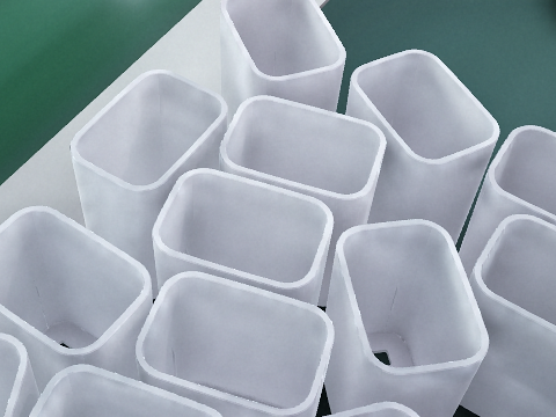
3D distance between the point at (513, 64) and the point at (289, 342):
0.179m
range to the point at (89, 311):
0.248m
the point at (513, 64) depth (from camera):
0.348m
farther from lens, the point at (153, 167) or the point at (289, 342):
the point at (153, 167)
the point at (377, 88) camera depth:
0.271m
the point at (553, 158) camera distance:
0.253m
